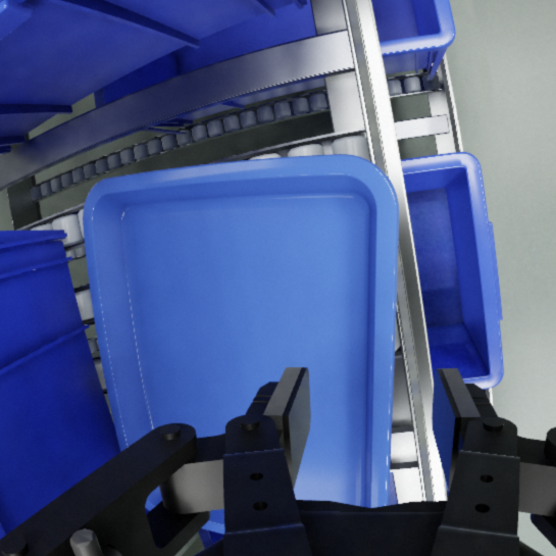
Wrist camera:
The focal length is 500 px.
The spot at pixel column 331, row 219 sits 32.2 cm from the camera.
The spot at pixel column 76, row 463 sits 38.2 cm from the camera.
Measured from the camera, the farther of the spot at pixel column 549, row 310 and the spot at pixel column 229, row 457 is the spot at pixel column 549, row 310.
From the viewpoint of this photo, the spot at pixel column 476, row 221 is 59.1 cm away.
From the viewpoint of this photo, the spot at pixel column 53, row 157 is 43.0 cm away.
The direct distance between the spot at pixel column 535, row 395 and the spot at pixel column 76, row 463 works out to 96.7 cm.
In this image, the depth of the spot at pixel column 535, row 395 is roughly 97.9 cm.
Straight-line distance, the spot at pixel column 549, row 310 to the spot at pixel column 476, row 221: 49.2 cm.
